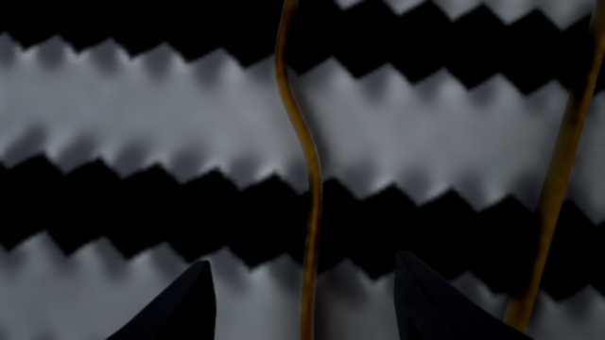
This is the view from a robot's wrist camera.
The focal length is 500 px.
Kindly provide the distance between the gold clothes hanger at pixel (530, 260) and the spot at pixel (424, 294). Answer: 2.8 in
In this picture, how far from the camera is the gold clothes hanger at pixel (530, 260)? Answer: 5.7 in
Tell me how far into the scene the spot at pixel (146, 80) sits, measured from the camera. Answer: 6.5 in
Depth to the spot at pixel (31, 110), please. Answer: 6.5 in
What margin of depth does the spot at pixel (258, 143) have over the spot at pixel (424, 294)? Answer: 2.9 in
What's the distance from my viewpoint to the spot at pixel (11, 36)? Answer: 6.8 in
